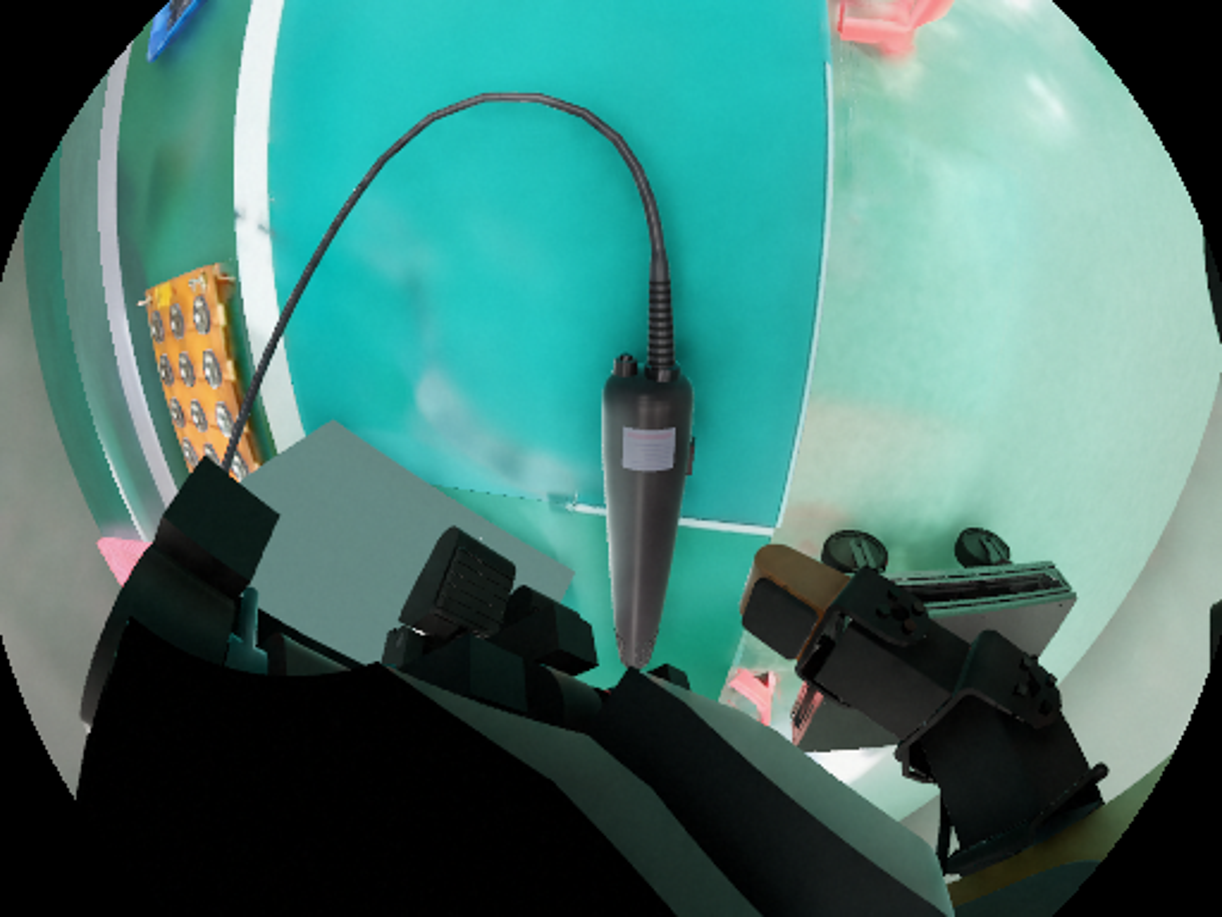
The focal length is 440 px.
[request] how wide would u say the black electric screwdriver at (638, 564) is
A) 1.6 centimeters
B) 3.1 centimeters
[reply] B) 3.1 centimeters
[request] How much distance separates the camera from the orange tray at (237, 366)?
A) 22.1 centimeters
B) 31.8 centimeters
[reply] A) 22.1 centimeters
